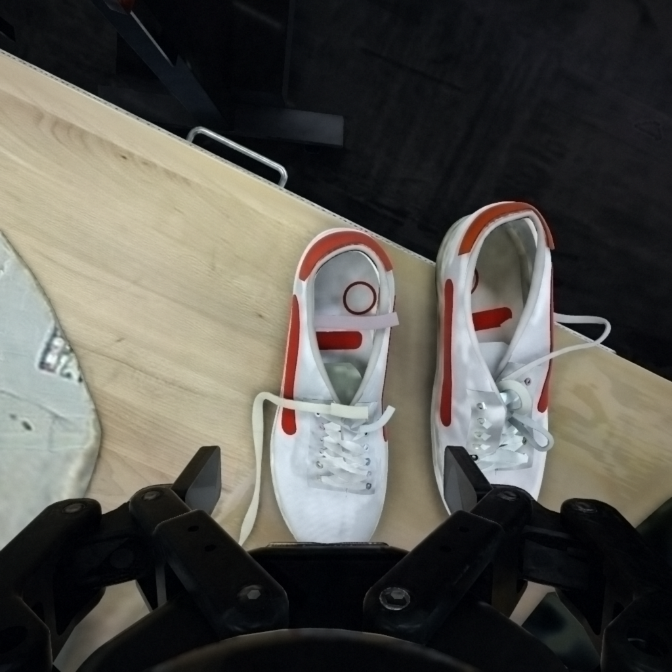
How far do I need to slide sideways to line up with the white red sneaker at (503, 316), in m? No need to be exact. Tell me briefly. Looks like 0.12 m to the right.
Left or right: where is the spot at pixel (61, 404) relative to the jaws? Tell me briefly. That's left.
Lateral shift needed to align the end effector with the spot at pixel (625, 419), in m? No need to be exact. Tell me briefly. Just about 0.22 m to the right.
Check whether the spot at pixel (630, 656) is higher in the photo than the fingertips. No.
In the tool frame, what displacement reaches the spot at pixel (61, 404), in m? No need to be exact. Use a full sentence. Move the gripper 0.20 m to the left, 0.02 m down and 0.14 m forward.
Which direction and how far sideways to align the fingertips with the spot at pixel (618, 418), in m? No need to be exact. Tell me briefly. Maybe 0.22 m to the right.
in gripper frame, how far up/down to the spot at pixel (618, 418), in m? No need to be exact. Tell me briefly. The gripper should go 0.04 m down.
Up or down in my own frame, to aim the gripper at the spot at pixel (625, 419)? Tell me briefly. It's down in the gripper's frame.
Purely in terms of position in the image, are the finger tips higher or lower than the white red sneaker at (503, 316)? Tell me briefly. In the image, the finger tips appear lower than the white red sneaker at (503, 316).
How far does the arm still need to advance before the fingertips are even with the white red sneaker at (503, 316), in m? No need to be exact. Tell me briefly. Approx. 0.13 m.
